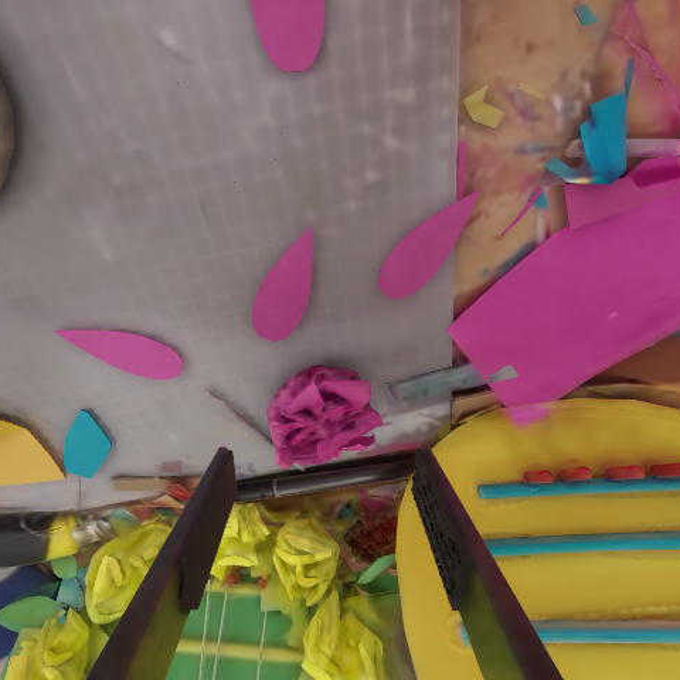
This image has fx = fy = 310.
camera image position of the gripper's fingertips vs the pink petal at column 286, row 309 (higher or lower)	lower
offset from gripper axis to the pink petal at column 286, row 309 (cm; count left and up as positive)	2.0, 6.5
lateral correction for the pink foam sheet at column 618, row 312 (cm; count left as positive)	-16.5
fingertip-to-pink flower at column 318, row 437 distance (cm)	3.0
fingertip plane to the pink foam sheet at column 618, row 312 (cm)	5.3
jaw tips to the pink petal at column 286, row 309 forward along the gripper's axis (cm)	4.5
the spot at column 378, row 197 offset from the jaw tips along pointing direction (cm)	4.4
